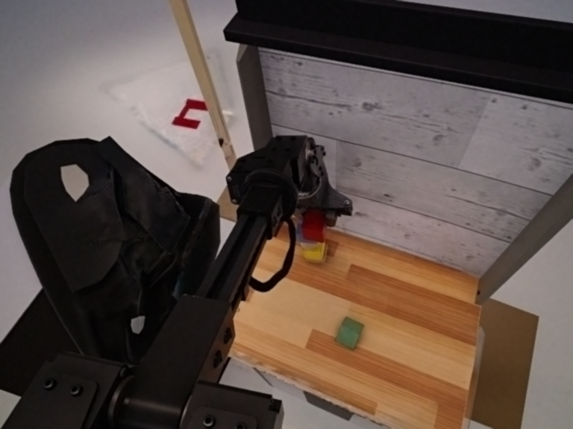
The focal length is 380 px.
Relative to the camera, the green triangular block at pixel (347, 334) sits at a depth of 54.5 cm.
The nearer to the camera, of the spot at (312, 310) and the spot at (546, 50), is the spot at (546, 50).
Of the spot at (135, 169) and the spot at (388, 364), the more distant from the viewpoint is the spot at (135, 169).
